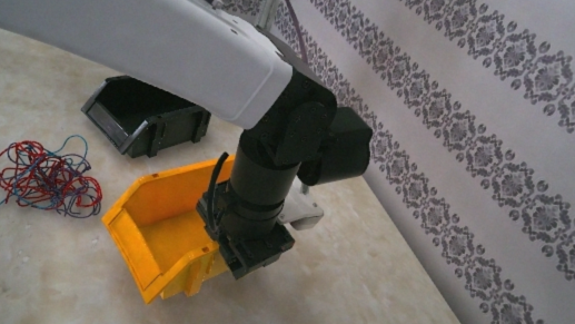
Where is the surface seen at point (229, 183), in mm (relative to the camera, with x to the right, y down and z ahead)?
(-54, 20, 382)

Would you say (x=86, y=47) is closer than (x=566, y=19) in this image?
Yes

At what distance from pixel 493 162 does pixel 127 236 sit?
0.495 meters

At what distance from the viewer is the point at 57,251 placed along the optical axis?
1.590 ft

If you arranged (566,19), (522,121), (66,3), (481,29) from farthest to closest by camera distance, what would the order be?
(481,29), (522,121), (566,19), (66,3)

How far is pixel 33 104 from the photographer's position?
2.165ft

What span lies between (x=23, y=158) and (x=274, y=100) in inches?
18.58

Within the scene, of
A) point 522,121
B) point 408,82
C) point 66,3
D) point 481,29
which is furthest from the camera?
point 408,82

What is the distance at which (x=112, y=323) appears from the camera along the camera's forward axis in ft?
1.453

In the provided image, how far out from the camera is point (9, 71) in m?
0.700

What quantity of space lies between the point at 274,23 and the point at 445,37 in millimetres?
656

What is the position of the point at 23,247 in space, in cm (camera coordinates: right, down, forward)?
(-30.5, 9.9, 47.5)

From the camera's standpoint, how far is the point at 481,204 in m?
0.591

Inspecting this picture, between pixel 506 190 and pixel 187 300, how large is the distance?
0.449 metres

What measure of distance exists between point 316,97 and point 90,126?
509 millimetres

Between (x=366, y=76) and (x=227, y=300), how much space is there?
1.734 feet

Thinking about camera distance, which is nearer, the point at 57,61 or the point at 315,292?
the point at 315,292

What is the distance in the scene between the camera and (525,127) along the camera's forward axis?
0.534m

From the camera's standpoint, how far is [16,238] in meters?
0.480

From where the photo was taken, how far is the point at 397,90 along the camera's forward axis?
0.746 metres

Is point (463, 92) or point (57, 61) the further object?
point (57, 61)

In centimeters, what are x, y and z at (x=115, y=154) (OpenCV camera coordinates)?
(-26.8, -1.2, 63.4)

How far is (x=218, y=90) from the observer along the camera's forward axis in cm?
24.8
